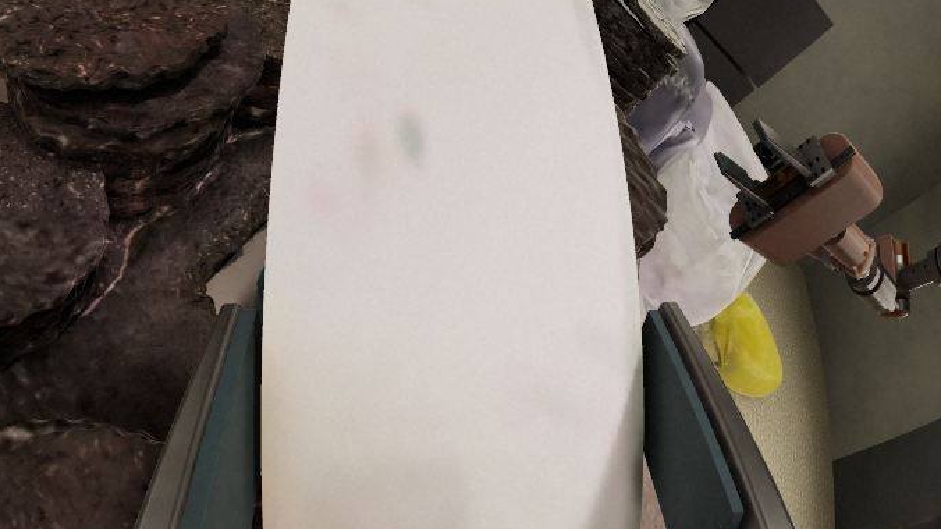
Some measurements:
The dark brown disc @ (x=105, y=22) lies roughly 13.6 inches from the fingertips.
